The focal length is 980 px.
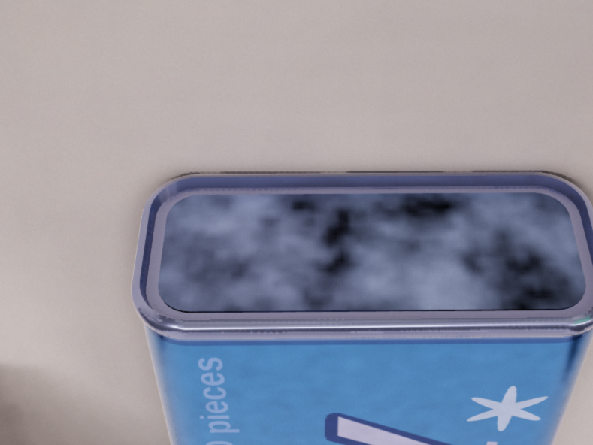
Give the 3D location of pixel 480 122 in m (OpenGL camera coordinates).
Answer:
(0.016, 0.009, -0.085)

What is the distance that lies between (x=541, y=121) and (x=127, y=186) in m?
0.038

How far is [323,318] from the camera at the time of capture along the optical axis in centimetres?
8.0

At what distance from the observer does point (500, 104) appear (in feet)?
0.273

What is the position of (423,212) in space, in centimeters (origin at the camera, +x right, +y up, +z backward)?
(1.1, 0.1, -8.7)

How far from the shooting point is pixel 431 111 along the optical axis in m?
0.084

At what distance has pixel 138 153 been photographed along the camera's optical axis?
0.289 feet

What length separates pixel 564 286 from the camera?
0.267 ft

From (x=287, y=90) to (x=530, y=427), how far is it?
3.8cm

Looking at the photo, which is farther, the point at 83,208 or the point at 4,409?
the point at 4,409

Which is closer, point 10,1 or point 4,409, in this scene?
point 10,1

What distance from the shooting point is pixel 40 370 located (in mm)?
115

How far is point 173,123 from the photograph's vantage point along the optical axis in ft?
0.280

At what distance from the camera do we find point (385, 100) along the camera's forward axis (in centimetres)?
8.3

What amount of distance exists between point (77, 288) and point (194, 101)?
0.030 m
